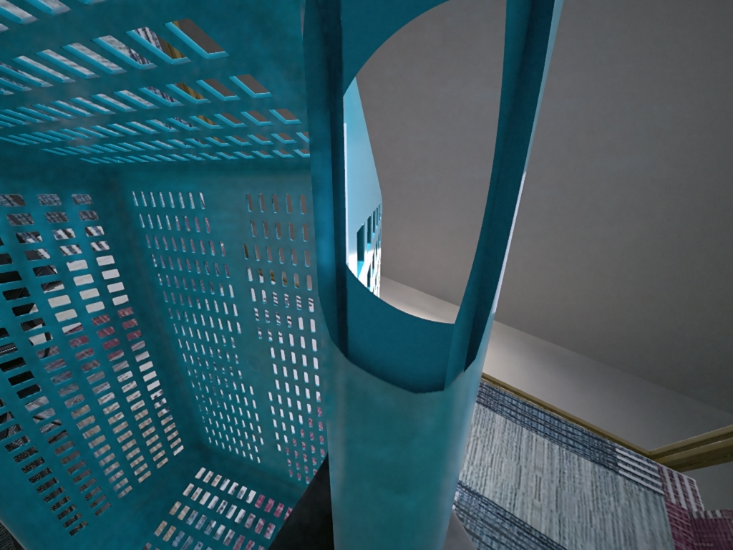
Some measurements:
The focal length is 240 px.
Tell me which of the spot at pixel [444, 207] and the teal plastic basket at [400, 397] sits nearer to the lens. It's the teal plastic basket at [400, 397].
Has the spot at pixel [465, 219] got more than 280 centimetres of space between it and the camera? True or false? False
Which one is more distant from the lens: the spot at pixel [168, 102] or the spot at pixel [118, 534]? My answer is the spot at pixel [118, 534].
